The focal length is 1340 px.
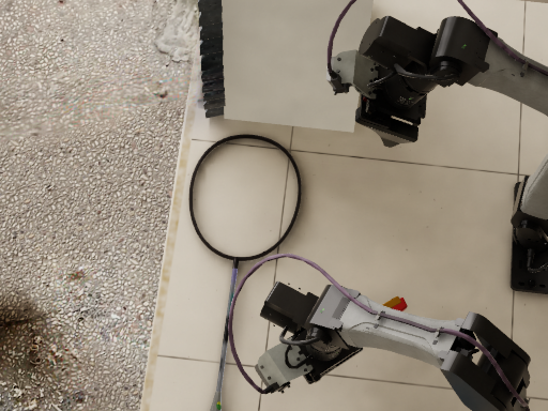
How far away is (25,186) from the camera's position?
103.69 inches

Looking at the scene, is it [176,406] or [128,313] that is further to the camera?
[128,313]

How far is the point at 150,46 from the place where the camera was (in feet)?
9.04

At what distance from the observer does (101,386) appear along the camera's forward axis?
98.09 inches

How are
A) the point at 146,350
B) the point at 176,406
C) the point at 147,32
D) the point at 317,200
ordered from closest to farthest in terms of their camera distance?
1. the point at 176,406
2. the point at 317,200
3. the point at 146,350
4. the point at 147,32

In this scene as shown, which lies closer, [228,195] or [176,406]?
[176,406]

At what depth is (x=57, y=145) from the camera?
2.67m

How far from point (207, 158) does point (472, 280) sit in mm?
503

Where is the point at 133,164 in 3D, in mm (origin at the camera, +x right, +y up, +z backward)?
(-278, 81, -2659)

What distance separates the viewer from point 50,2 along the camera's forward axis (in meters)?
2.78

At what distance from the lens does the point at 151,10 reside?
278.3cm

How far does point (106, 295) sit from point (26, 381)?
21.9cm

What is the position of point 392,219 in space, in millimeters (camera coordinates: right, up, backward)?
(203, -25, -2303)

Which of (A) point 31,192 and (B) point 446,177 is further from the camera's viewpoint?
(A) point 31,192

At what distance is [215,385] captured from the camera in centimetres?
217.5

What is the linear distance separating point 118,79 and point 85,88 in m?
0.07

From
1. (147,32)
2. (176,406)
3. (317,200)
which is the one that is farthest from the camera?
(147,32)

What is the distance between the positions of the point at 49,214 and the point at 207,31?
687mm

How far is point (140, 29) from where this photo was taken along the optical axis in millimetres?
2767

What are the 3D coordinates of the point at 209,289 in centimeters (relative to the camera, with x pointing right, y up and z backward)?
(-10.8, -14.0, -224.4)

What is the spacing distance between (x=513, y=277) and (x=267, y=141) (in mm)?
485

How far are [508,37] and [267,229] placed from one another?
1.922ft

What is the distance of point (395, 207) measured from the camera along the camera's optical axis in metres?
2.31
